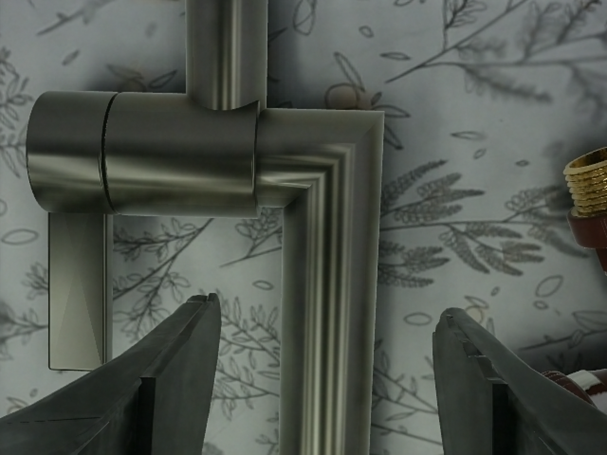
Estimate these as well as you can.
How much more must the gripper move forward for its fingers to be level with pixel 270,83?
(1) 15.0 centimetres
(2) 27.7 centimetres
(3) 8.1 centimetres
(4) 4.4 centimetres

(3)

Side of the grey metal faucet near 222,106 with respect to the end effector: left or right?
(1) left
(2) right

(1)

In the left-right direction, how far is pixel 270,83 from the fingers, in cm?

left 1.8 centimetres

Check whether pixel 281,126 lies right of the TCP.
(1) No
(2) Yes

(1)

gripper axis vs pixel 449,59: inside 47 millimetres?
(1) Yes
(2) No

(1)

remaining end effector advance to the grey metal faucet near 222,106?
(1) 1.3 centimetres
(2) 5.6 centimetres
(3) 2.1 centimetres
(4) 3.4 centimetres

(2)

